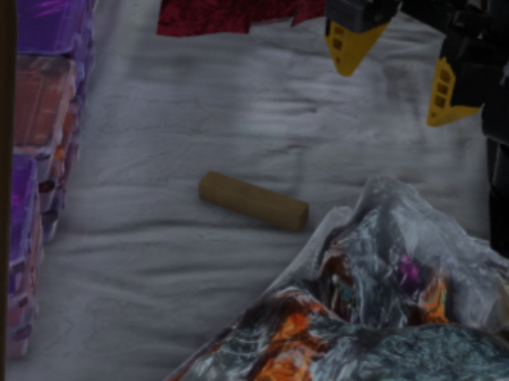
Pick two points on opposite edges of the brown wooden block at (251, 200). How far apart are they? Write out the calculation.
Physical span ~ 12.2 cm
Opposite edges: (199, 182), (308, 220)
Span in pixels = sqrt((308 - 199)**2 + (220 - 182)**2) = 115 px
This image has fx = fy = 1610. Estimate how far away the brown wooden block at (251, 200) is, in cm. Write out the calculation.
Depth = focal length * physical span / span in pixels = 1610 * 12.2 / 115 = 170.8 cm
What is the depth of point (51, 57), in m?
1.70
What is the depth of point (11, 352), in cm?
152.2
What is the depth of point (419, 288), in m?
1.51
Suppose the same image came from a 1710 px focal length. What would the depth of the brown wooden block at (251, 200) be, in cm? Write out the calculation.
Depth = focal length * physical span / span in pixels = 1710 * 12.2 / 115 = 181.4 cm
